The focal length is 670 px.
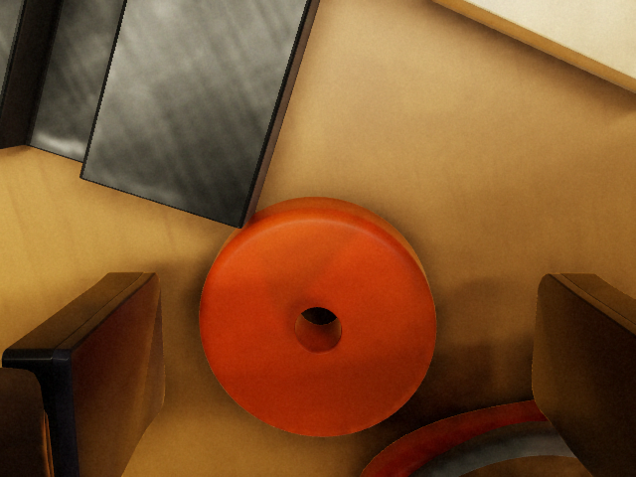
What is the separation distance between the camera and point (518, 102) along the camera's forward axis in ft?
0.362

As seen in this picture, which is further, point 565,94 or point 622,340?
point 565,94

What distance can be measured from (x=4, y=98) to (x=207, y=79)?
0.029m

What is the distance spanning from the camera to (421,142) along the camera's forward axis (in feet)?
0.366

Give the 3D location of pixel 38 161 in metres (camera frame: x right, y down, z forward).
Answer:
(-0.047, -0.013, 0.111)

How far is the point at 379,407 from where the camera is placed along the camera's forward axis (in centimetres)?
11.0

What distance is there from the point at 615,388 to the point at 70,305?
0.065 meters

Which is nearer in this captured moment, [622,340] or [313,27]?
[622,340]

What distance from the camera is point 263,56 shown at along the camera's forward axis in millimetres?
95

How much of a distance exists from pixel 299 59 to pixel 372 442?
0.227 feet

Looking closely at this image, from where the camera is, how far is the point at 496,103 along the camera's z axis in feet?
0.362

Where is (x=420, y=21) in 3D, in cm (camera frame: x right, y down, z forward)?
(1.7, -3.5, 10.7)

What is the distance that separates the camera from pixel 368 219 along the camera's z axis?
106 mm

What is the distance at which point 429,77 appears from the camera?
0.109m

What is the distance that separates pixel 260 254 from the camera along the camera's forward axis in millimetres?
104
